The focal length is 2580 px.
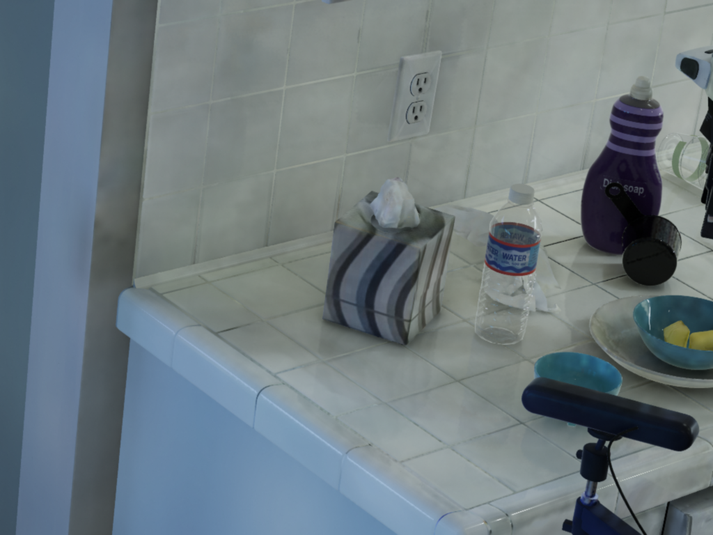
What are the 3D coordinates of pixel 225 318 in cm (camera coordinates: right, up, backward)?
(-15.6, -6.1, -307.9)

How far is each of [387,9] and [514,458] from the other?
652 millimetres

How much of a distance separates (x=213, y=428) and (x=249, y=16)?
1.608 feet

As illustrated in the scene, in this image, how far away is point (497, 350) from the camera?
3.089 m

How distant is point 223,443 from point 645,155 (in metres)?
0.693

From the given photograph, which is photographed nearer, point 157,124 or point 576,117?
point 157,124

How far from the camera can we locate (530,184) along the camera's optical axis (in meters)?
3.527

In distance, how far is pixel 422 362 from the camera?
3039 mm

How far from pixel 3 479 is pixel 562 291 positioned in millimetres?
762

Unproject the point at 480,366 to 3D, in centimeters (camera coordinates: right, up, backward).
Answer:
(14.6, -11.7, -304.6)

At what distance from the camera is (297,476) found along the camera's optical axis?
292.9cm

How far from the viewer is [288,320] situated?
3094mm

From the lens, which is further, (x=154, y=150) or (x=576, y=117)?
(x=576, y=117)

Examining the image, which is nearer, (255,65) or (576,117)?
(255,65)

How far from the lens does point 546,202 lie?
3501mm

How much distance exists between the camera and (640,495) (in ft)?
9.419

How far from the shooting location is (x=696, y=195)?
11.766 feet

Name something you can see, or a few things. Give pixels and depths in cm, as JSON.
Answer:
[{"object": "clear water bottle", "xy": [516, 265], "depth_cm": 304.9}, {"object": "black scooper", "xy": [658, 250], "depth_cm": 327.2}, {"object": "striped tissue box", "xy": [403, 247], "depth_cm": 302.2}]
